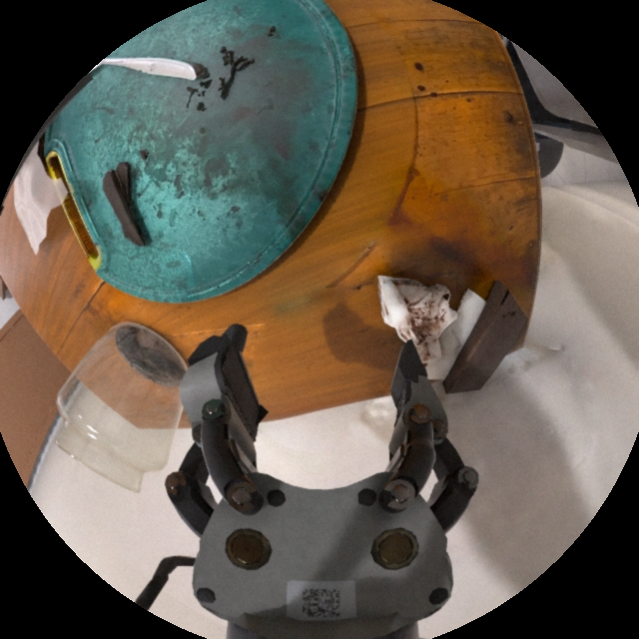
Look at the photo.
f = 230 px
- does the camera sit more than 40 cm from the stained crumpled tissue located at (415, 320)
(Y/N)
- N
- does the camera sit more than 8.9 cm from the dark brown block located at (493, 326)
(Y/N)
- Y
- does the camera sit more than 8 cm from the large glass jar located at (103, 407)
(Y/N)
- Y
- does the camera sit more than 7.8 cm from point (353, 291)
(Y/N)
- Y
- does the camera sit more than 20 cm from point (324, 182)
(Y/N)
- N
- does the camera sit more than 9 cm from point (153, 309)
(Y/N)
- Y
